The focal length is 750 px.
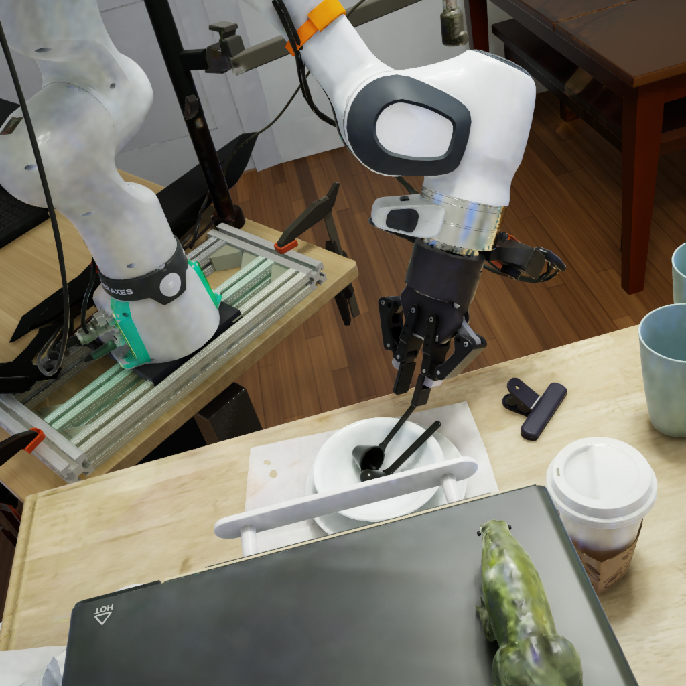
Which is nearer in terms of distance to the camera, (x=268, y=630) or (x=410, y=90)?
(x=268, y=630)

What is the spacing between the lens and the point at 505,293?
7.980ft

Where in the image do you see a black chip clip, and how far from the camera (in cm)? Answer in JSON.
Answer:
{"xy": [536, 406], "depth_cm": 84.6}

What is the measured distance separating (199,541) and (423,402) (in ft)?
0.94

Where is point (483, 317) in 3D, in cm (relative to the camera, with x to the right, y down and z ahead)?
(44.3, -7.9, 236.4)

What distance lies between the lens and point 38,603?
31.52 inches

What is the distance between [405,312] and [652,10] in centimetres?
174.9

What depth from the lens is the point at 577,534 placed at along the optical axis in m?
0.65

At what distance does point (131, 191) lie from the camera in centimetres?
92.7

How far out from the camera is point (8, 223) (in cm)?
156.2

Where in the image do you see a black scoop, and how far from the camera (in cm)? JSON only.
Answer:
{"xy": [371, 459], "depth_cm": 82.3}

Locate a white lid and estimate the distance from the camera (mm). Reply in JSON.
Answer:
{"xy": [585, 488], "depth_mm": 631}

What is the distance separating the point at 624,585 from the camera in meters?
0.68

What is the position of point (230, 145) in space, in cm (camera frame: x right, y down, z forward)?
(-22.8, -40.2, 151.8)

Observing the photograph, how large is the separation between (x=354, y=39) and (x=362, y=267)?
6.369 feet

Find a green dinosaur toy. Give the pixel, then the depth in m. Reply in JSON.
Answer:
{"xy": [524, 615], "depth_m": 0.410}

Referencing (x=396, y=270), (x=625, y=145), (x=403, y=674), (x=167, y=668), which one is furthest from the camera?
(x=396, y=270)

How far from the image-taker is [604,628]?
0.45m

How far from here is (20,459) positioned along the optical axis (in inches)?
41.37

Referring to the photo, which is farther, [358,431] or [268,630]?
[358,431]

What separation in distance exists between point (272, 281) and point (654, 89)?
1.24m
